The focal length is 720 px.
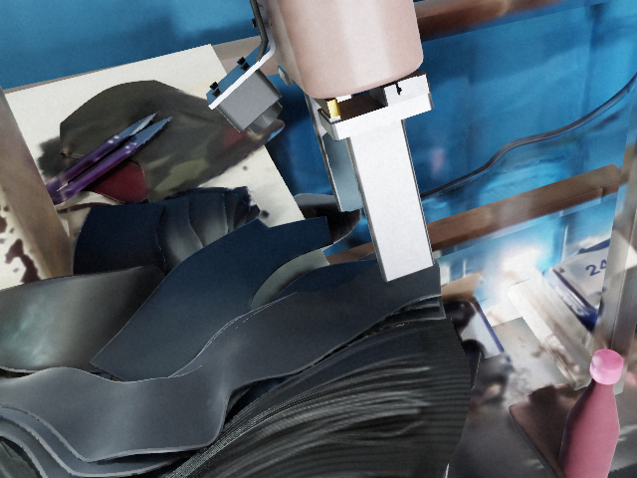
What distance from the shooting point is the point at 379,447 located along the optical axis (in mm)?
251

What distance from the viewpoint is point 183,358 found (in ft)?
1.050

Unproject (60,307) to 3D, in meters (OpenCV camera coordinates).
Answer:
(-0.131, 0.035, 0.363)

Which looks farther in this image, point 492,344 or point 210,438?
point 492,344

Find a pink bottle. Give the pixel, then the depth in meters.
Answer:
(586, 444), 0.991 meters

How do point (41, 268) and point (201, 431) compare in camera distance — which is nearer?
point (201, 431)

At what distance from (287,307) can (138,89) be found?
0.364 m

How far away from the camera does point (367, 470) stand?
0.802ft

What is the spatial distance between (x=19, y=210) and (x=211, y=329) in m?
0.122

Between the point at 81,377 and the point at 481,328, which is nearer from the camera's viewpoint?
the point at 81,377

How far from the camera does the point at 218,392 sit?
279mm

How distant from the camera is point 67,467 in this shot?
9.96 inches

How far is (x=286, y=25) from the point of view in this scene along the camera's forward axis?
0.245 m

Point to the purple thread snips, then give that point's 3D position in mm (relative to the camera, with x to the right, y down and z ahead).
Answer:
(90,174), at (-166, -47, 521)

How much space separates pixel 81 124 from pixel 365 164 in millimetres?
391

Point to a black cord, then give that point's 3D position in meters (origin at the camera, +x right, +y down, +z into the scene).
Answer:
(449, 184), at (0.176, -0.073, 0.961)

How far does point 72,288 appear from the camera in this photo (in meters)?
0.370

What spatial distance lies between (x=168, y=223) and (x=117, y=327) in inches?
4.07

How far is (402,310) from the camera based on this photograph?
0.323 meters

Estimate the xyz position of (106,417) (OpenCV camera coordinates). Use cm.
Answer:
(-8.2, 6.9, 27.6)
